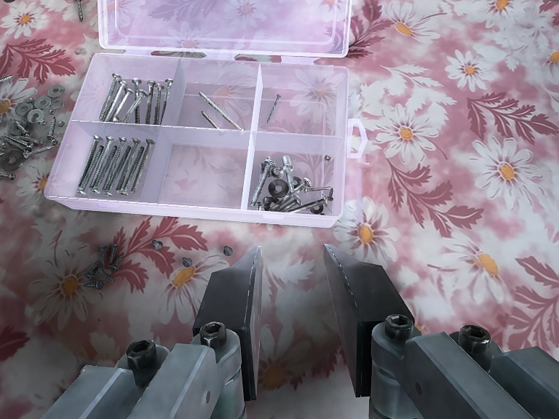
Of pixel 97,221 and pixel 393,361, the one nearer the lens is pixel 393,361.
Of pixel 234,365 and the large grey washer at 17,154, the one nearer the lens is pixel 234,365.
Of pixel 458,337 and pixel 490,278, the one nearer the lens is pixel 458,337.
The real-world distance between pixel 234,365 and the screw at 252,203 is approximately 25 cm.
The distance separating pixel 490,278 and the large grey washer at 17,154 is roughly 44 cm.
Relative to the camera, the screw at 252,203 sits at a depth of 32 cm.
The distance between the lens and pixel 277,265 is 31 cm.
